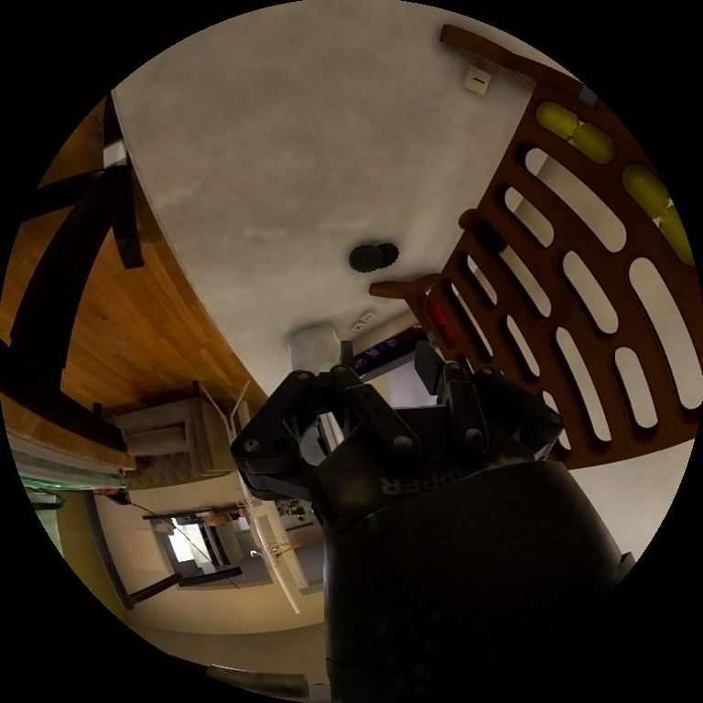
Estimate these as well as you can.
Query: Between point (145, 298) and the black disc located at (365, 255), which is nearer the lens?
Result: the black disc located at (365, 255)
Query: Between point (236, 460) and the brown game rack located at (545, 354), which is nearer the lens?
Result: point (236, 460)
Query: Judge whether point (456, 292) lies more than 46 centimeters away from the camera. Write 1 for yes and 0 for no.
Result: 0
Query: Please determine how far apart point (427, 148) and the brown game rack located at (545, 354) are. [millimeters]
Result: 169 millimeters
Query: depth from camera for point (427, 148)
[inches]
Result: 5.2 inches
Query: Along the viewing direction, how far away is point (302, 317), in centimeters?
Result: 28.8 centimeters
